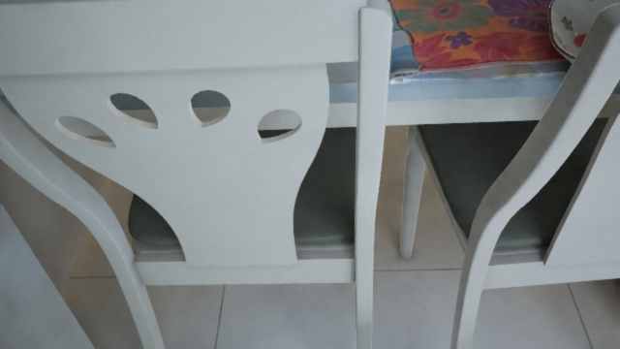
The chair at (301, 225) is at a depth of 82.7 cm.
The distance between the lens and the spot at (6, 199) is 112.2 cm.
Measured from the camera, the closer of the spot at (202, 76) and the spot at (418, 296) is the spot at (202, 76).
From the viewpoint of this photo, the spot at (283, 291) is 130.5 cm away.
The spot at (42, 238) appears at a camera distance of 125.1 cm.
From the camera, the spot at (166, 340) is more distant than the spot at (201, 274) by 38.9 cm.
